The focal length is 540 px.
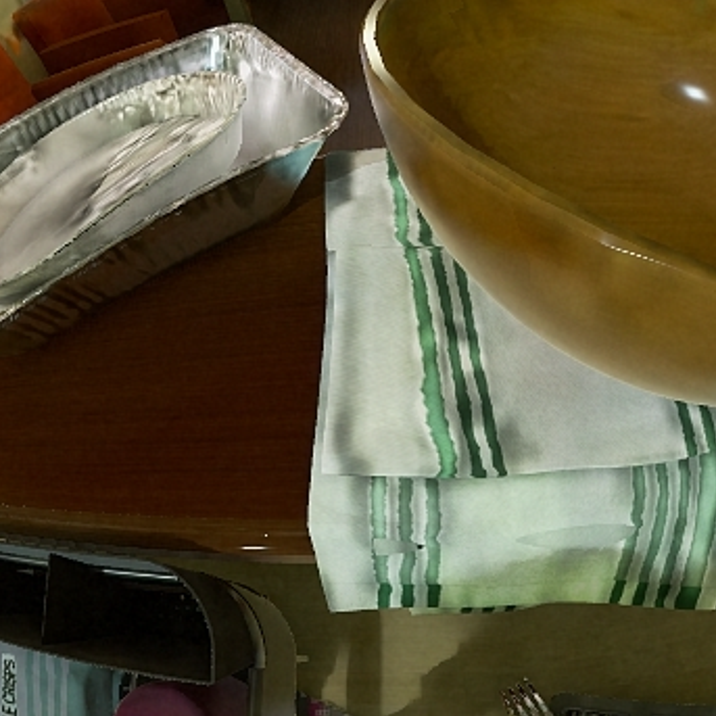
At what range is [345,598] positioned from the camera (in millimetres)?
228

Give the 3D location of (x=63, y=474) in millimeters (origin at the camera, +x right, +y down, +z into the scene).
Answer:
(-163, 65, 263)

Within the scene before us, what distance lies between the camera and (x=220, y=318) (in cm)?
30.2

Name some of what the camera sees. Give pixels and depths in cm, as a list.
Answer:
- grey rack [7,575]: 29.8 cm
- foil tray [184,232]: 28.9 cm

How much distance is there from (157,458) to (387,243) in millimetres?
172

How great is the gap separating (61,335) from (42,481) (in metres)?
0.10

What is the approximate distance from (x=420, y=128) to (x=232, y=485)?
0.18m

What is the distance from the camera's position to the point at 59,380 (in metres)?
0.30

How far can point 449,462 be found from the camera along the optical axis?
22.3 centimetres

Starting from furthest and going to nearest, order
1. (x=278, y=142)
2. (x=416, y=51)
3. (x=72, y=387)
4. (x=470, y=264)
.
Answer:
(x=278, y=142), (x=72, y=387), (x=416, y=51), (x=470, y=264)

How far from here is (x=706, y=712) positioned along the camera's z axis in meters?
0.23

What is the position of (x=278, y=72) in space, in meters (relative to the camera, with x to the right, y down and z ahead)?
(-0.057, -0.206, 0.347)

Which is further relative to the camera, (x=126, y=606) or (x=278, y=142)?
(x=278, y=142)

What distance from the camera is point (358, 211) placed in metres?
0.32

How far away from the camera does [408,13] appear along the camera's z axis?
0.715 feet

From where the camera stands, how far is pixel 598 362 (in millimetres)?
166

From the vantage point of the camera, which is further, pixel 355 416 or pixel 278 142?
pixel 278 142

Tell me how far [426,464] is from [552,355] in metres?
0.08
